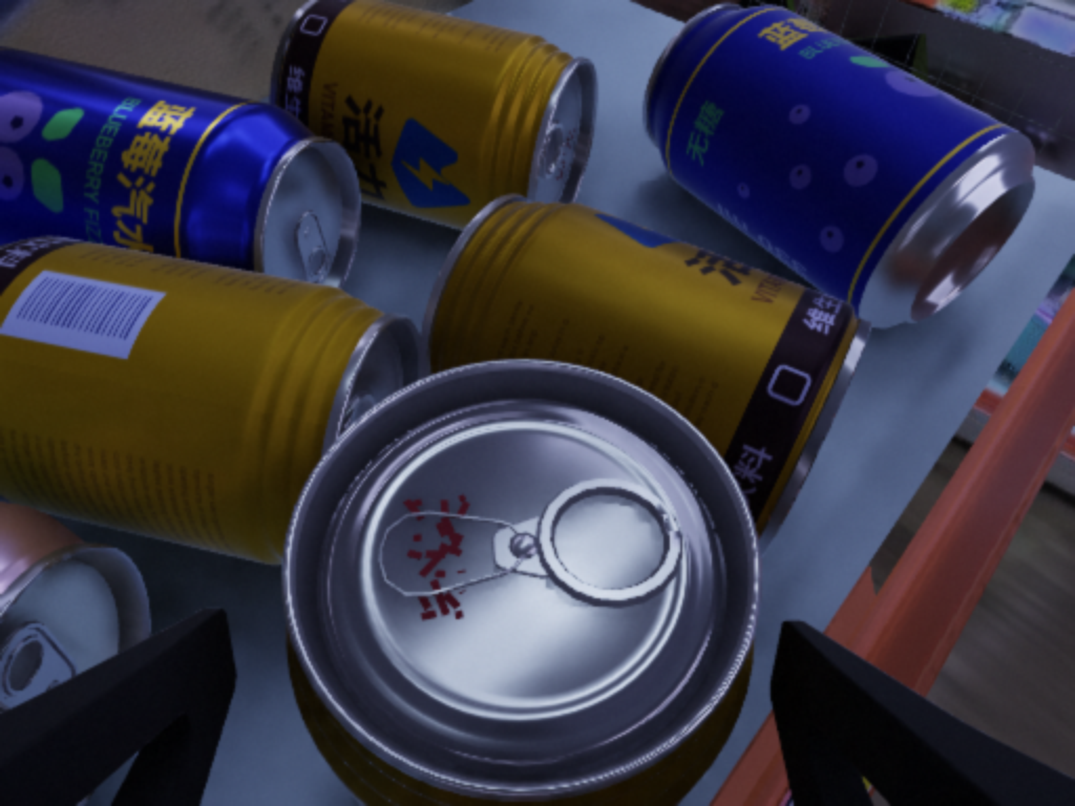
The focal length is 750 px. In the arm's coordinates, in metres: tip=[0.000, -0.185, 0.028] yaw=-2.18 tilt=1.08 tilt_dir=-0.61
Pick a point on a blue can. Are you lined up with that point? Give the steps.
Blue can: at (723, 99)
Where the gripper would land, going straight down: (507, 751)
Offset right in the image ≈ 0.061 m
Offset up in the image ≈ 0.180 m
Image right, in the arm's axes = (cos(yaw), sin(yaw)) = (cos(-2.18), sin(-2.18)) = (-0.572, -0.820)
Image up, in the arm's axes = (-sin(yaw), cos(yaw)) = (0.820, -0.572)
Move = offset right × image right + offset up × image up = 0.061 × (-0.572, -0.820) + 0.180 × (0.820, -0.572) = (0.113, -0.153) m
New position = tip + move = (0.000, -0.185) + (0.113, -0.153) = (0.113, -0.338) m
Distance to move = √(0.113² + (-0.153)²) = 0.190 m
Lined up (within 0.02 m)? 0.190 ≥ 0.02, so no
